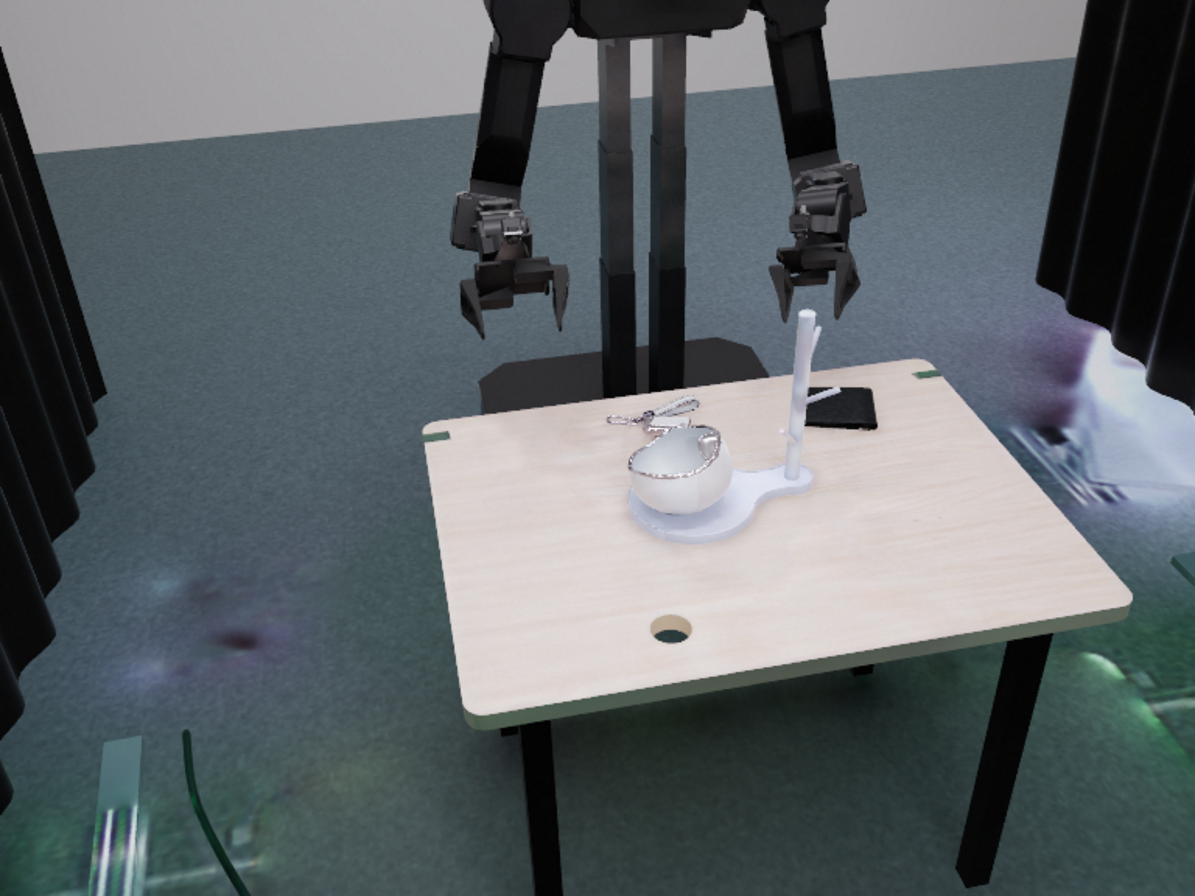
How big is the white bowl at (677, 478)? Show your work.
True span ≈ 12.9 cm
Edges: (636, 494), (728, 448)
Span in the image = √((728 − 636)² + (494 − 448)²) = 103 px
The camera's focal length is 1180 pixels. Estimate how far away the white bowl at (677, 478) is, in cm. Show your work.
Distance from the camera = focal length × true span / span in the image = 1180 × 12.9 / 103 = 147.8 cm
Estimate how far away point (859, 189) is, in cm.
189.6
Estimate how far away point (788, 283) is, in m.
1.71
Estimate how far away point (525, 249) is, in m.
1.62
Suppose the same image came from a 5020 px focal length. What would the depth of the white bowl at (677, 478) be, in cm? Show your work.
Distance from the camera = focal length × true span / span in the image = 5020 × 12.9 / 103 = 628.7 cm
